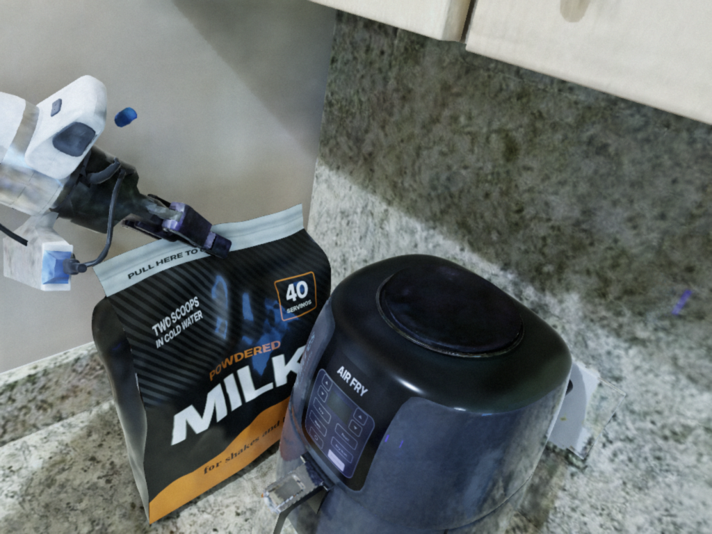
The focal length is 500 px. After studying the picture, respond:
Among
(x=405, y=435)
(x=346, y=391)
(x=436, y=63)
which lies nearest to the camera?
(x=405, y=435)

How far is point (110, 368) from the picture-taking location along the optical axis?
1.833 ft

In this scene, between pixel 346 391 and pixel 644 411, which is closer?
pixel 346 391

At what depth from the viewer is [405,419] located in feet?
1.417

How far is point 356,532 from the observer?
1.658 feet

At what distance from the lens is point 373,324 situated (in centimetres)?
48.4

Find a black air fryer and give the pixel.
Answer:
(446,351)

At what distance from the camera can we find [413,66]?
63.2 centimetres

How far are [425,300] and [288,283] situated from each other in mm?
206

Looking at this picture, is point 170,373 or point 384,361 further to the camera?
point 170,373

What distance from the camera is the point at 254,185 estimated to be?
75.4 cm

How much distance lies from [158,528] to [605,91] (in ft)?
2.130

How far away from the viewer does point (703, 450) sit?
0.505 metres

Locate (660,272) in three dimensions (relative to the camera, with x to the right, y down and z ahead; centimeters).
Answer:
(29.8, 0.5, 48.9)

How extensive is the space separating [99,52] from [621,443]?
713 millimetres

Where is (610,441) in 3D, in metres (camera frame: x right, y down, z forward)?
(0.293, 0.201, 0.575)

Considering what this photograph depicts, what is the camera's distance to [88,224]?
0.460 meters

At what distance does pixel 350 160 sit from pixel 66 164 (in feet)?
1.401
